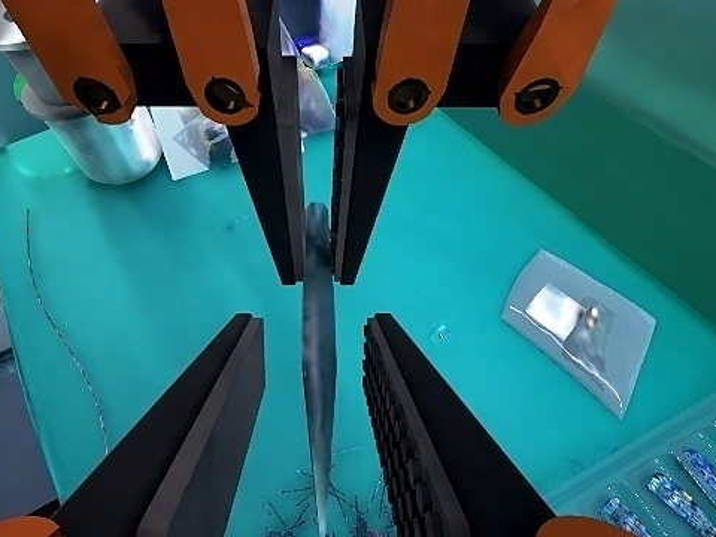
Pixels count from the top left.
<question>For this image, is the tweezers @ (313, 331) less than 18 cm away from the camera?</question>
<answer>Yes.</answer>
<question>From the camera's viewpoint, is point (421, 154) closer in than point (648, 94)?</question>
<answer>Yes.</answer>
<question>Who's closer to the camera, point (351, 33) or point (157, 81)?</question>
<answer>point (157, 81)</answer>
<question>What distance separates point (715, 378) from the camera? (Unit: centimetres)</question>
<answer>21.4</answer>
